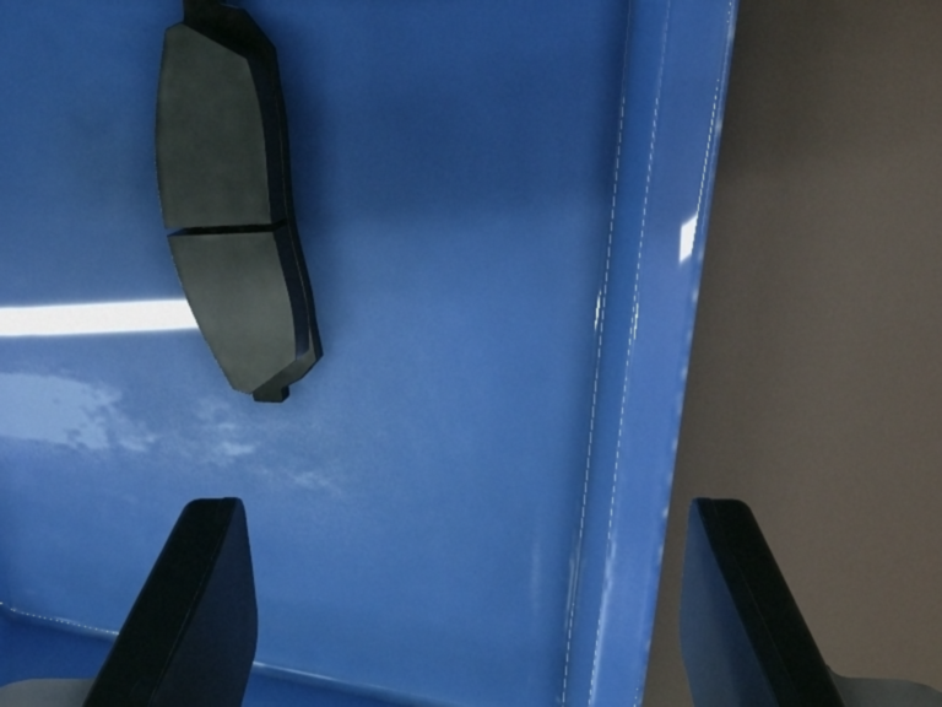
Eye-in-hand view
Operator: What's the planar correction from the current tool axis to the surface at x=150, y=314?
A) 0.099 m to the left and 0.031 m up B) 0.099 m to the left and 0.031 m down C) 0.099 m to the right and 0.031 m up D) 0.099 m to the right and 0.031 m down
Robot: B)
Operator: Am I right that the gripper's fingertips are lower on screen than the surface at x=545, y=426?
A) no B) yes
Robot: B)
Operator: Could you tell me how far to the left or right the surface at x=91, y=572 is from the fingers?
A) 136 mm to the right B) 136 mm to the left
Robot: B)
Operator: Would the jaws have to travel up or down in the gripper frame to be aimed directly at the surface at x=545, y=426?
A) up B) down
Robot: B)
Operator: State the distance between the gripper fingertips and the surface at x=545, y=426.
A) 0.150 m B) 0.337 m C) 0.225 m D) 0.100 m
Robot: A)
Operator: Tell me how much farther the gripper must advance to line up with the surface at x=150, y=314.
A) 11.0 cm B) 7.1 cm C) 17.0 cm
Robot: C)
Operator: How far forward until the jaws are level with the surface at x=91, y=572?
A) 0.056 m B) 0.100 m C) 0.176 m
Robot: C)
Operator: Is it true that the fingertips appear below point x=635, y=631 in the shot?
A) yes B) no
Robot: B)
